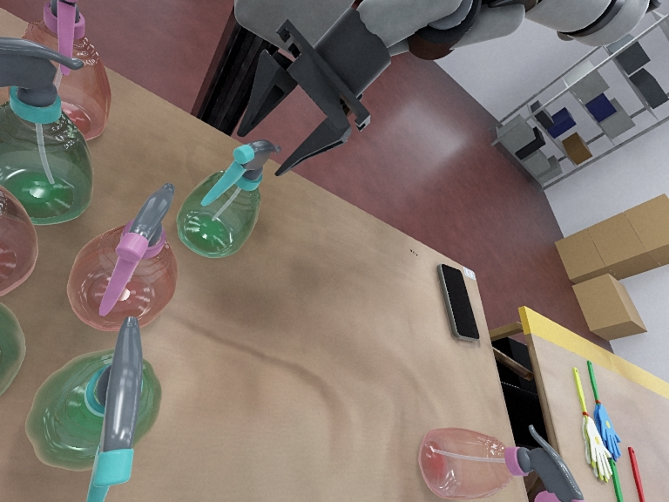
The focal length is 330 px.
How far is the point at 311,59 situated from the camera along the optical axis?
0.27 meters

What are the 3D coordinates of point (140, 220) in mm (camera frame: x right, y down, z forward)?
(-120, -19, 207)

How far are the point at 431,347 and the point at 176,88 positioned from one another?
5.229 ft

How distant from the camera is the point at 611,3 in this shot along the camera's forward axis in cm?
33.4

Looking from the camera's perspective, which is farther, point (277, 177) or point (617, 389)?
point (617, 389)

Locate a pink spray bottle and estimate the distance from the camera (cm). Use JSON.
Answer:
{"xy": [470, 454], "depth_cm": 42.5}

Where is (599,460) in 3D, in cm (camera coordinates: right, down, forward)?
(57.4, 45.3, 72.1)

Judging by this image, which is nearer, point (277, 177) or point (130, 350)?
point (130, 350)

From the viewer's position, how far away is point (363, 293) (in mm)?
571

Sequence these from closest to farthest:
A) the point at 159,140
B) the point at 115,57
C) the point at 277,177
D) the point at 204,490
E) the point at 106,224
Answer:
1. the point at 204,490
2. the point at 106,224
3. the point at 159,140
4. the point at 277,177
5. the point at 115,57

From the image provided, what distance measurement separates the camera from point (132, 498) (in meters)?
0.29

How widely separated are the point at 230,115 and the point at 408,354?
748 millimetres

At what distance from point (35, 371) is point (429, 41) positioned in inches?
17.05

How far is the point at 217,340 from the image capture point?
39.0cm

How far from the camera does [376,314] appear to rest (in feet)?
1.86

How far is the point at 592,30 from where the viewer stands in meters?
0.36

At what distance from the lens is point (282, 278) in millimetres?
484

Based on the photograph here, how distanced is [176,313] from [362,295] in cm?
29.6
